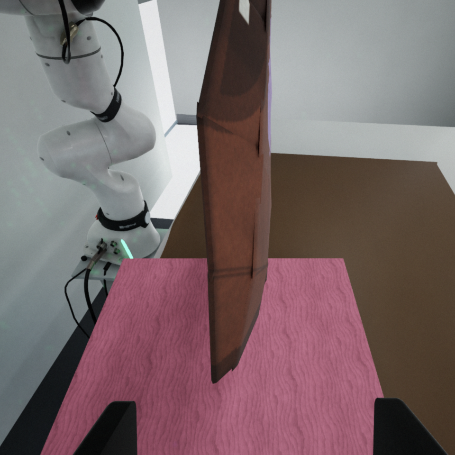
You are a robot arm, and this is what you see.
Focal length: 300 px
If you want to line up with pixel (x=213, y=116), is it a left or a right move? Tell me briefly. That's left.
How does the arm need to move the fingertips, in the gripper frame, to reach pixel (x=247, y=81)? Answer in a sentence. You'd move 0.1 cm to the left, 13.6 cm up and 10.0 cm forward.
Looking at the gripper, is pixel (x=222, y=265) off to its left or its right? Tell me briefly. Hmm, left.
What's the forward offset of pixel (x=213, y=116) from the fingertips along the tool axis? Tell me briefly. Approximately 6.9 cm.
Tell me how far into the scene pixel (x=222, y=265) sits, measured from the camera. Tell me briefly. Looks like 16.0 cm.
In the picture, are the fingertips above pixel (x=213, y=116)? No.
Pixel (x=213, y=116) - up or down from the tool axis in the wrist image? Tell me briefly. Move the hand up.
